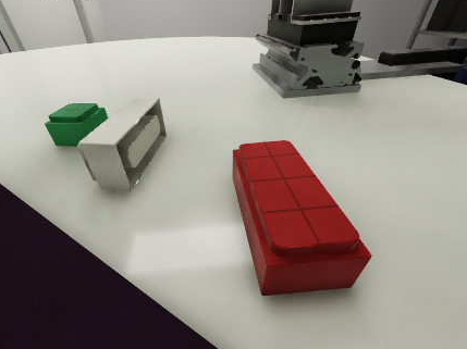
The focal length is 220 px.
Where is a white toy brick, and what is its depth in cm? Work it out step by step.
Location: (144, 127)
Edges: (108, 117), (147, 166)
Span in the image = √((147 − 108)² + (166 − 117)²) = 63 px
True span ≈ 3.7 cm
Depth = focal length × true span ÷ span in the image = 220 × 3.7 ÷ 63 = 12.9 cm
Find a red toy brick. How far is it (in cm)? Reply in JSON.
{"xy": [308, 257], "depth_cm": 6.4}
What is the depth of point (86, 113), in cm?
16.2
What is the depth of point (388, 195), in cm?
10.8
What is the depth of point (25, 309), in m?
0.073
